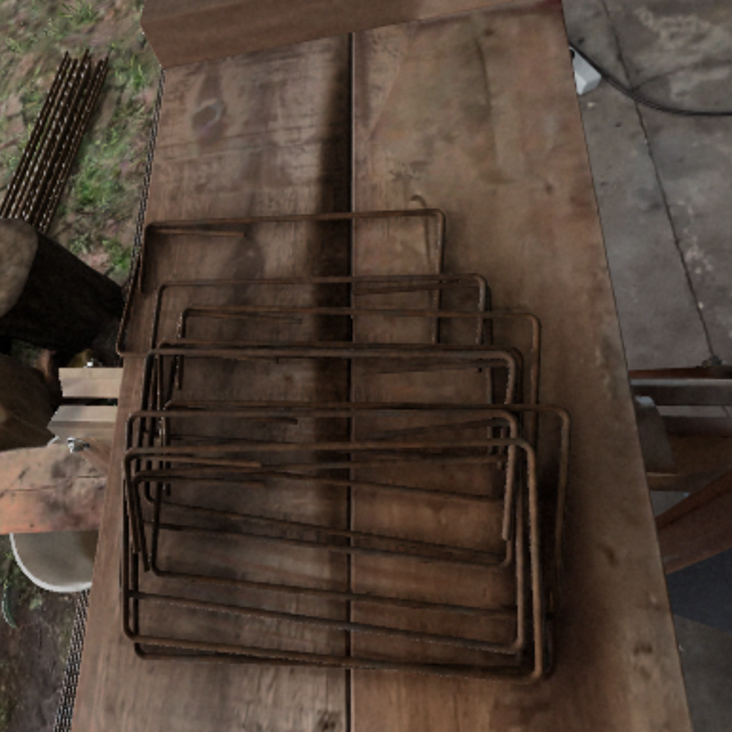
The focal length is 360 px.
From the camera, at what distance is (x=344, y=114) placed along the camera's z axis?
1.017 ft

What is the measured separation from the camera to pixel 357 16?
13.15 inches

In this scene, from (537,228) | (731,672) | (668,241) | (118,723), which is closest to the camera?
(118,723)

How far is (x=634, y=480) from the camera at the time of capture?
19.8cm

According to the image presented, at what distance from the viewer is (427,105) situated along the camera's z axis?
12.14 inches

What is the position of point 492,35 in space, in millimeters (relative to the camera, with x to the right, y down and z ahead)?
(81, -222, 331)

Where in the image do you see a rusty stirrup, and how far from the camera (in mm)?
(194, 308), 227 mm

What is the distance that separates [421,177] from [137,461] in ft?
0.864

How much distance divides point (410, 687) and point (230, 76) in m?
0.448

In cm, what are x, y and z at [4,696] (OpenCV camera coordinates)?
(-100.8, 92.6, 68.6)

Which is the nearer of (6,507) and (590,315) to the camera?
(590,315)

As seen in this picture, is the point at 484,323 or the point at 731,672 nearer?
the point at 484,323

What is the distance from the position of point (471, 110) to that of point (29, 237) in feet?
3.561

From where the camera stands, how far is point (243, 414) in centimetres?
18.5

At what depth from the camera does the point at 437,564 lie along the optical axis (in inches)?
6.85

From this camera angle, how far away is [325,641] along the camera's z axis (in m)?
0.162

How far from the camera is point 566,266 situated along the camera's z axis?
25.1cm

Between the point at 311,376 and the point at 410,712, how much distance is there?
0.612ft
